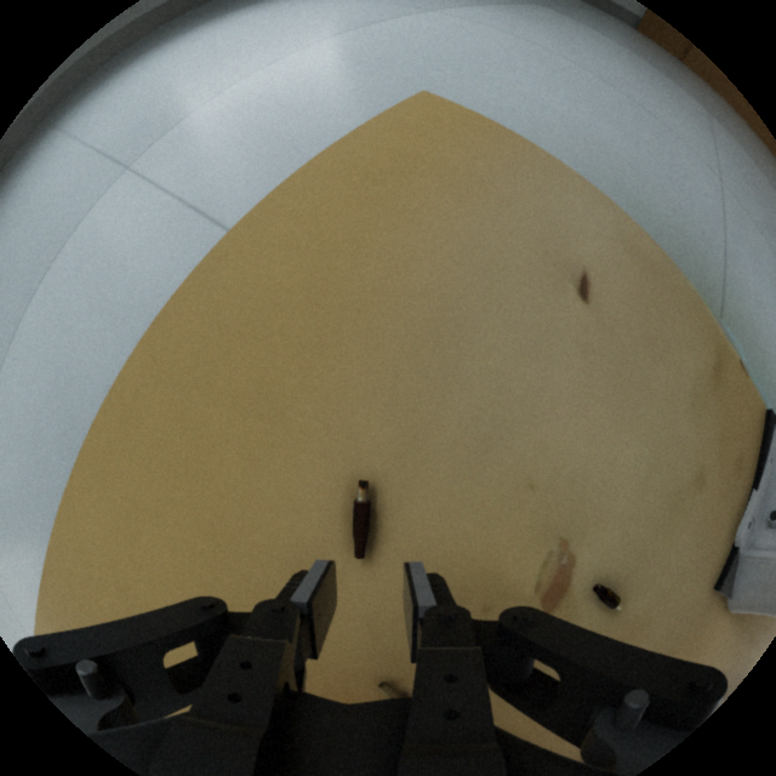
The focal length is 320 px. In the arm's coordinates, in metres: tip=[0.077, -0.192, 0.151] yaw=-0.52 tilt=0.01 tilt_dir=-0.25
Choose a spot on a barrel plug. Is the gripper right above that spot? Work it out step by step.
Barrel plug: at (360, 546)
Going straight down, the gripper lands at: (374, 542)
Error right in the image ~ -0.007 m
Error up in the image ~ 0.000 m
Image right, in the arm's axes = (cos(yaw), sin(yaw)) = (cos(-0.52), sin(-0.52)) = (0.868, -0.497)
Image up, in the arm's axes = (-sin(yaw), cos(yaw)) = (0.497, 0.868)
Move = error right * image right + error up * image up = -0.007 * (0.868, -0.497) + 0.000 * (0.497, 0.868) = (-0.006, 0.003) m
New position = tip + move = (0.077, -0.192) + (-0.006, 0.003) = (0.071, -0.189) m
Length of the move = sqrt((-0.006)**2 + 0.003**2) = 0.007 m
Lined up (within 0.02 m)? 0.007 < 0.02, so yes
